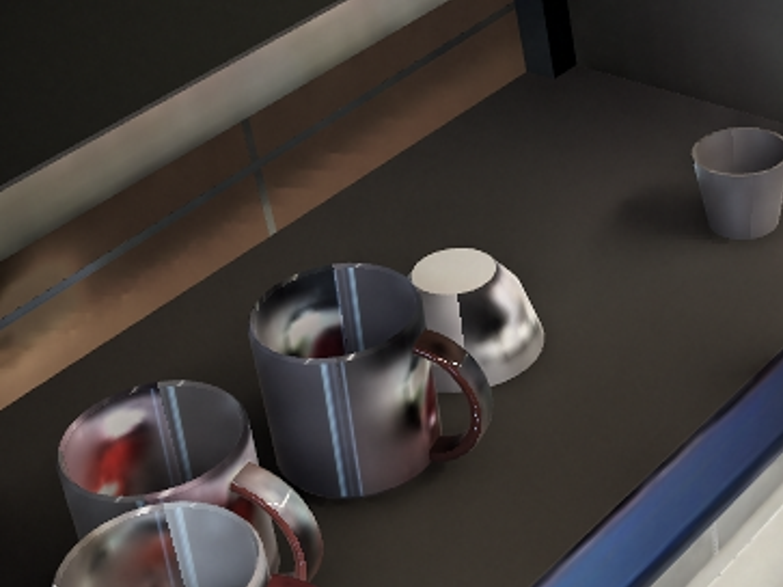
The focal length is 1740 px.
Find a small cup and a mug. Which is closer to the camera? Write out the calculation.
Small cup: pixel (749, 160), depth ≈ 100.5 cm
Mug: pixel (328, 322), depth ≈ 85.8 cm
Compare the depths: 85.8 < 100.5
Answer: mug
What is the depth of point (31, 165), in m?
0.508
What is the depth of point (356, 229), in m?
1.033
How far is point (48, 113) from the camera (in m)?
0.536
